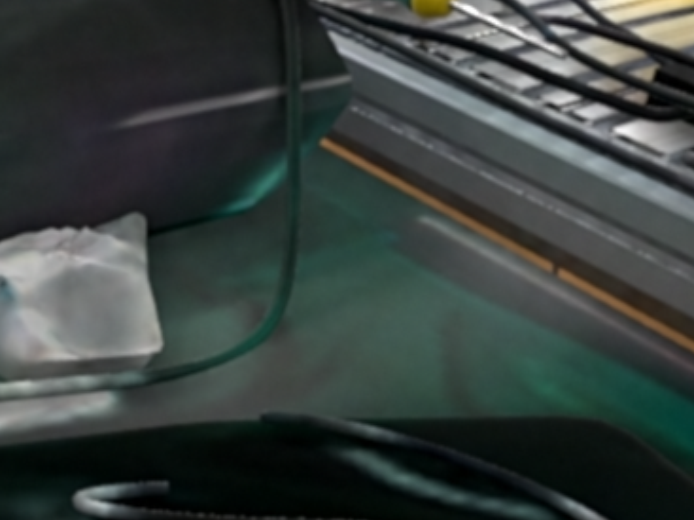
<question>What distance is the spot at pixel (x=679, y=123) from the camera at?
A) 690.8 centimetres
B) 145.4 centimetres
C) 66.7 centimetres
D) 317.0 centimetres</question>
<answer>C</answer>
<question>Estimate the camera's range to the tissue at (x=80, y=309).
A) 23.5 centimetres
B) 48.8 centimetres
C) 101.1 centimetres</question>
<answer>B</answer>
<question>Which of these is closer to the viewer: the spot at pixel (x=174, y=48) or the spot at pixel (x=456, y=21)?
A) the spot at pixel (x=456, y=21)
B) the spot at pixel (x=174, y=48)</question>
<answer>B</answer>
